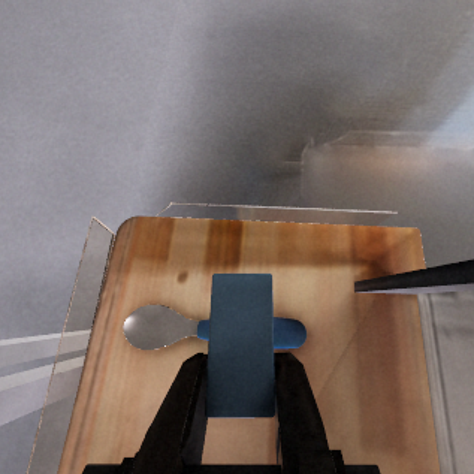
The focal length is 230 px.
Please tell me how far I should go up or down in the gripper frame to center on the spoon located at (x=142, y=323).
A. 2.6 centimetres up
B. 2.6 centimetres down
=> B
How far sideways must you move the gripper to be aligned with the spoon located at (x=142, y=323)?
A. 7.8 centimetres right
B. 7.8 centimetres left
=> B
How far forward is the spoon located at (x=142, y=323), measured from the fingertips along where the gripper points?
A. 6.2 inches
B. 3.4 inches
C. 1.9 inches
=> C
